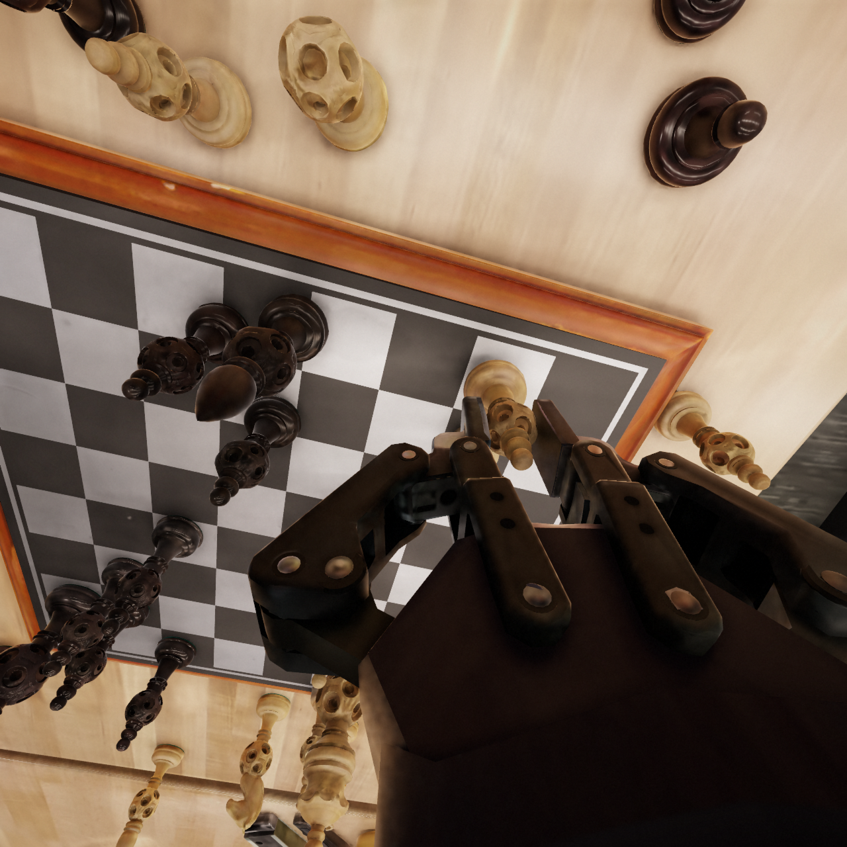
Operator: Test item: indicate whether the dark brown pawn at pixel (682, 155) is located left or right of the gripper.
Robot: right
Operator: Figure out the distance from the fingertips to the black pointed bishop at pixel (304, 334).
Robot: 4 inches
